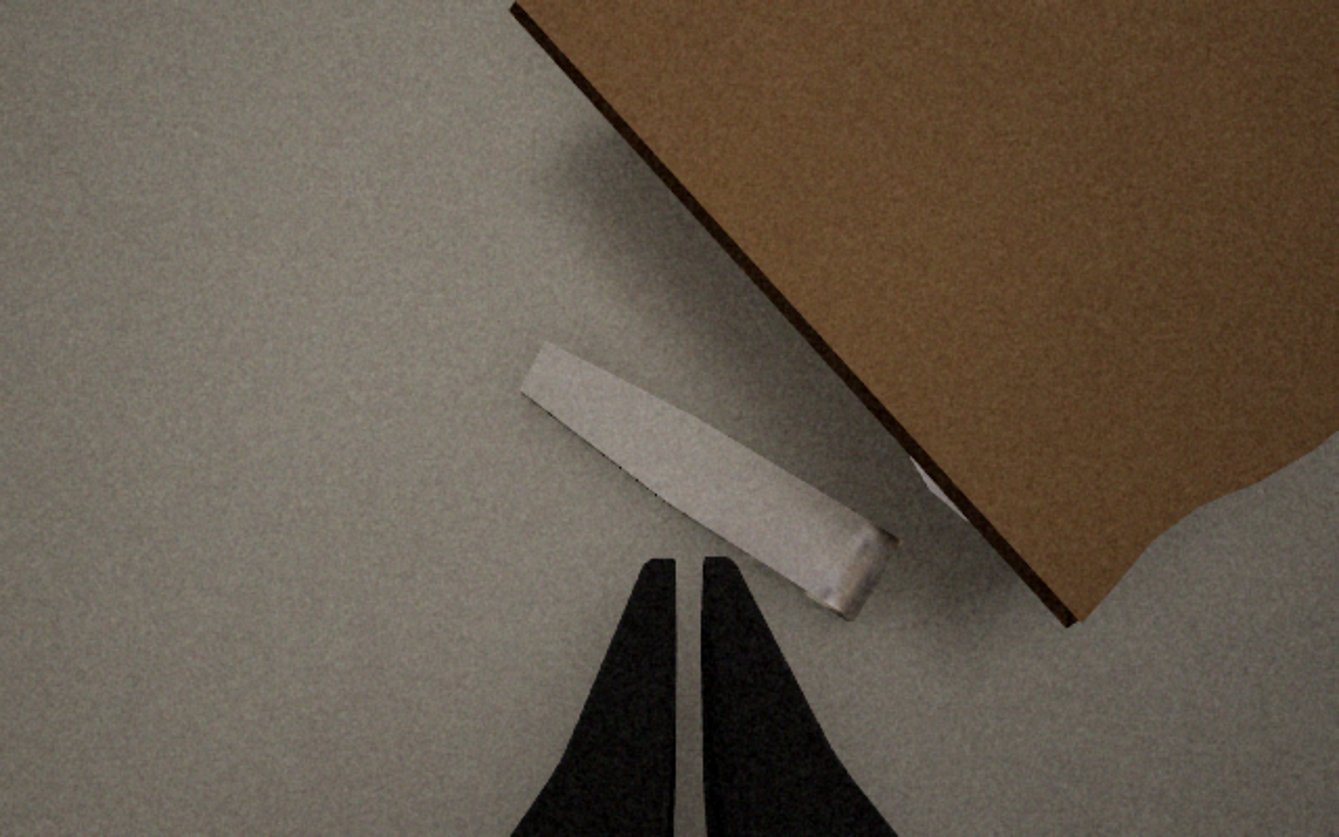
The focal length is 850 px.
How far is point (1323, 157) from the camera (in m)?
0.091
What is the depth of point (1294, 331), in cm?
9.1
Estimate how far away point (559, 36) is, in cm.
11.8
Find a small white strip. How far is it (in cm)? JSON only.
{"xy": [681, 471], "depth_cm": 14.0}
